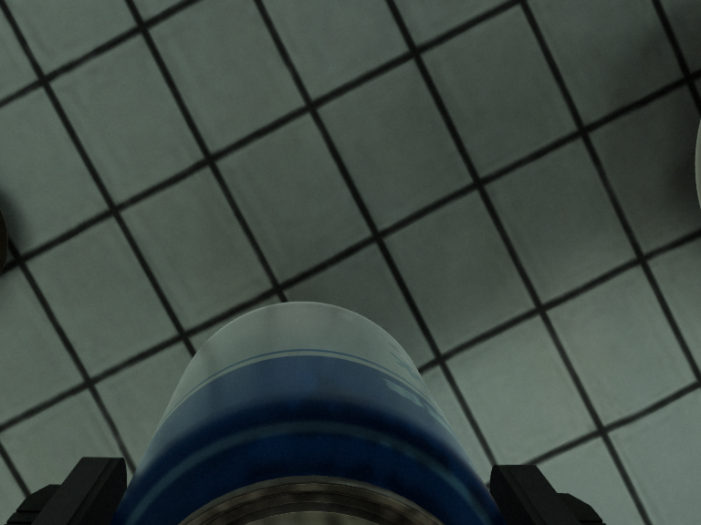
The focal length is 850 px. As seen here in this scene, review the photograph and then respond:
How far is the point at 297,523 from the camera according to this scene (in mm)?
111

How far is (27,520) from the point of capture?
0.13m

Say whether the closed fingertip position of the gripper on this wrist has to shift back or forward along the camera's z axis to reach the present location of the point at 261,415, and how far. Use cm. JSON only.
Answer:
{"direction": "back", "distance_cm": 2.7}

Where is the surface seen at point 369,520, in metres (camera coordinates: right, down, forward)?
(0.002, 0.034, 0.112)

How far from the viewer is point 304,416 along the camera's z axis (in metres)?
0.12

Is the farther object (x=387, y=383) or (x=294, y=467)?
(x=387, y=383)

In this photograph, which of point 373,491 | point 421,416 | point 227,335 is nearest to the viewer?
point 373,491

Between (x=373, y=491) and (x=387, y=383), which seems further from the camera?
(x=387, y=383)

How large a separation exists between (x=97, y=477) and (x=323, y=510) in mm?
44

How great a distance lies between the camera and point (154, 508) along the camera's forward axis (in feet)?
0.39

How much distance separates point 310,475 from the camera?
0.11m

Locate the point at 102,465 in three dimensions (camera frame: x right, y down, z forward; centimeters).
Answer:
(-4.1, 3.4, 14.0)

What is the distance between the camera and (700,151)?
0.24 metres

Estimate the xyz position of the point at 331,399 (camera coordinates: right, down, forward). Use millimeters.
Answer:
(-3, 20, 125)

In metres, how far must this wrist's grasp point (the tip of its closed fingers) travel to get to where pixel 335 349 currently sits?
0.03

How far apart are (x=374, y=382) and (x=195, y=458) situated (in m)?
0.04

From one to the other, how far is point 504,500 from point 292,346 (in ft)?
0.15

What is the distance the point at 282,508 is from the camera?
11.2 centimetres

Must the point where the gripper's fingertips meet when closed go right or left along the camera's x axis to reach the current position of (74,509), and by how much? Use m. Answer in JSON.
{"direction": "left", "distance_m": 0.033}

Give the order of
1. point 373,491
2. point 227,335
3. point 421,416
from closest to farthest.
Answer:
1. point 373,491
2. point 421,416
3. point 227,335

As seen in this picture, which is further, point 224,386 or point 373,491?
point 224,386

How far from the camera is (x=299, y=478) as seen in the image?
4.35 inches

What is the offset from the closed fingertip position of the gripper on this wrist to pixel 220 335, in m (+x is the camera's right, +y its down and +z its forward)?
(-0.023, -0.027, 0.047)

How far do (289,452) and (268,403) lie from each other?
0.40 inches

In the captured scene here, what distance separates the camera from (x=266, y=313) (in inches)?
7.80
